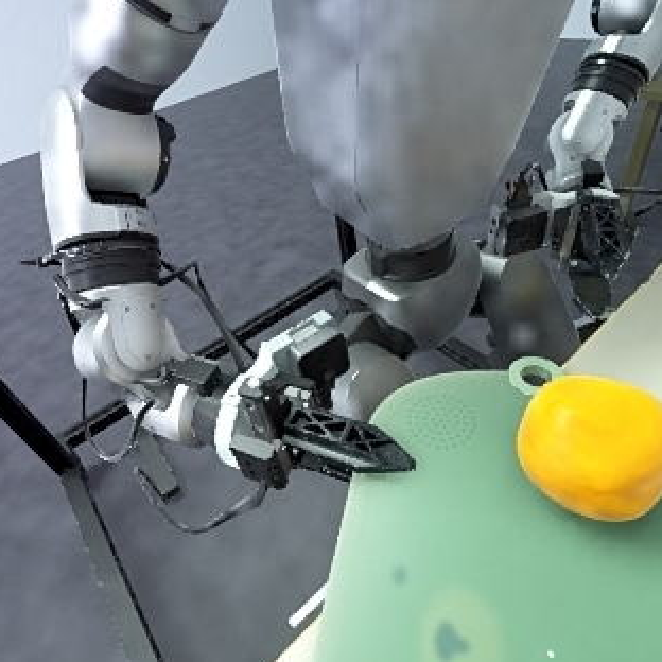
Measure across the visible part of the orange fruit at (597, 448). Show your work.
Actual span ~ 6.2 cm
Opposite edges: (576, 513), (619, 382)
Apparent span = sqrt((619 - 576)**2 + (513 - 382)**2) = 138 px
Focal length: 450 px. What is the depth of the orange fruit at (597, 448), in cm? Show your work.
Distance from the camera = focal length * actual span / apparent span = 450 * 6.2 / 138 = 20.2 cm
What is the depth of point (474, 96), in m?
0.288
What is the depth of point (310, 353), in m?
0.309
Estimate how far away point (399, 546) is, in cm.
22.3
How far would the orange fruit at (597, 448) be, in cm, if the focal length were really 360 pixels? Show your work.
Distance from the camera = focal length * actual span / apparent span = 360 * 6.2 / 138 = 16.2 cm
